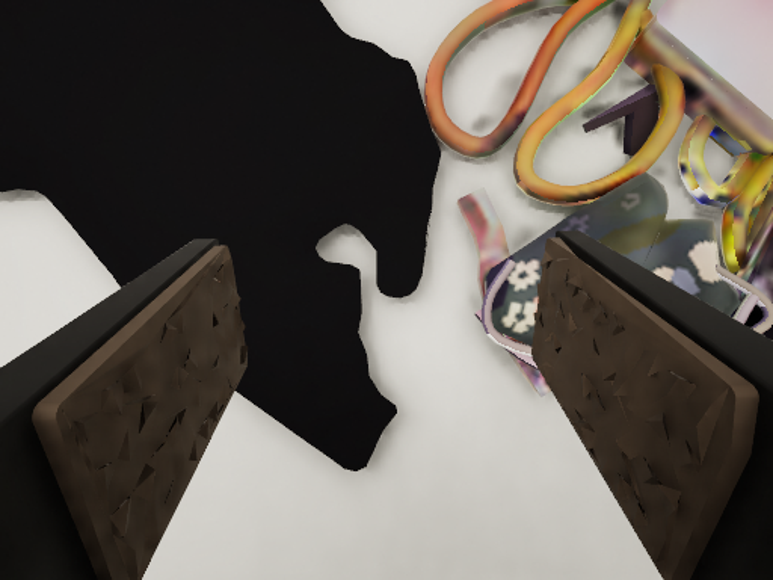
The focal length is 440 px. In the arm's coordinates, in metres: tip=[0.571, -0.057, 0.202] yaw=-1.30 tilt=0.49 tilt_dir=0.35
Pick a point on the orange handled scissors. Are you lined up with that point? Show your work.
Orange handled scissors: at (556, 197)
Going straight down, the gripper lands at: (396, 315)
Error right in the image ≈ 0.073 m
Error up in the image ≈ 0.051 m
Image right, in the arm's axes = (cos(yaw), sin(yaw)) = (cos(-1.30), sin(-1.30)) = (0.267, -0.964)
Image up, in the arm's axes = (-sin(yaw), cos(yaw)) = (0.964, 0.267)
Move = error right × image right + error up × image up = 0.073 × (0.267, -0.964) + 0.051 × (0.964, 0.267) = (0.069, -0.057) m
New position = tip + move = (0.571, -0.057) + (0.069, -0.057) = (0.640, -0.114) m
Distance to move = √(0.069² + (-0.057)²) = 0.089 m
Lined up (within 0.02 m)? 0.089 ≥ 0.02, so no
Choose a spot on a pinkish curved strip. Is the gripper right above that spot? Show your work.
Pinkish curved strip: at (489, 233)
Going straight down, the gripper lands at: (396, 315)
Error right in the image ≈ 0.043 m
Error up in the image ≈ 0.037 m
Image right, in the arm's axes = (cos(yaw), sin(yaw)) = (cos(-1.30), sin(-1.30)) = (0.267, -0.964)
Image up, in the arm's axes = (-sin(yaw), cos(yaw)) = (0.964, 0.267)
Move = error right × image right + error up × image up = 0.043 × (0.267, -0.964) + 0.037 × (0.964, 0.267) = (0.047, -0.032) m
New position = tip + move = (0.571, -0.057) + (0.047, -0.032) = (0.618, -0.089) m
Distance to move = √(0.047² + (-0.032)²) = 0.057 m
Lined up (within 0.02 m)? 0.057 ≥ 0.02, so no
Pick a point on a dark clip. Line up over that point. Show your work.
Dark clip: at (634, 112)
Going straight down, the gripper lands at: (396, 315)
Error right in the image ≈ 0.116 m
Error up in the image ≈ 0.094 m
Image right, in the arm's axes = (cos(yaw), sin(yaw)) = (cos(-1.30), sin(-1.30)) = (0.267, -0.964)
Image up, in the arm's axes = (-sin(yaw), cos(yaw)) = (0.964, 0.267)
Move = error right × image right + error up × image up = 0.116 × (0.267, -0.964) + 0.094 × (0.964, 0.267) = (0.122, -0.087) m
New position = tip + move = (0.571, -0.057) + (0.122, -0.087) = (0.693, -0.144) m
Distance to move = √(0.122² + (-0.087)²) = 0.150 m
Lined up already (within 0.02 m)? 0.150 ≥ 0.02, so no
